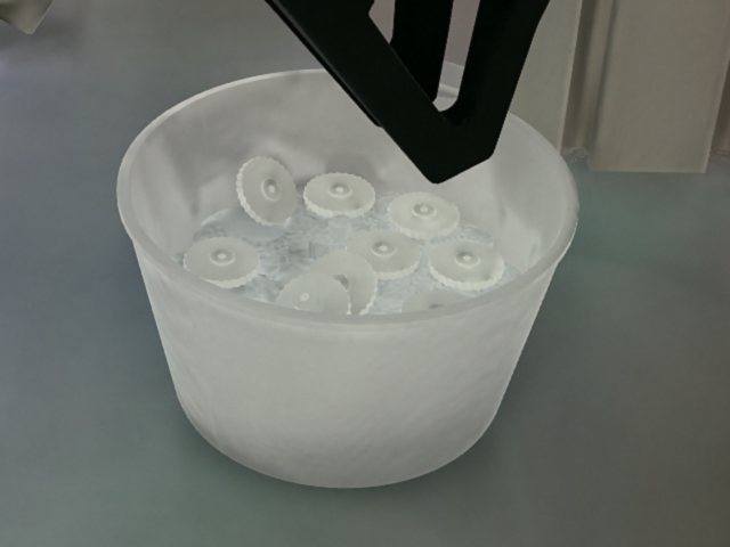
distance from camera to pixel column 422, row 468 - 315 mm
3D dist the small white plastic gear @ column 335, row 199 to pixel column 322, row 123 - 21 mm
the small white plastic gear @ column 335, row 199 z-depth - 342 mm
